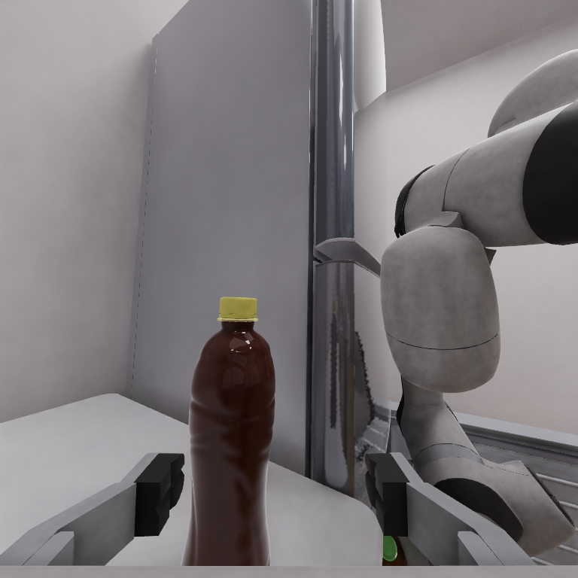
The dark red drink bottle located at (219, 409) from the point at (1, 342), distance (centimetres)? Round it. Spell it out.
Fifty-four centimetres.

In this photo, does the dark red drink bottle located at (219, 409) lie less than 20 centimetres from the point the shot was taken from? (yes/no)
Yes.

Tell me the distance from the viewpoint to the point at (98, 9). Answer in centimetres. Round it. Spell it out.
Fifty-two centimetres.

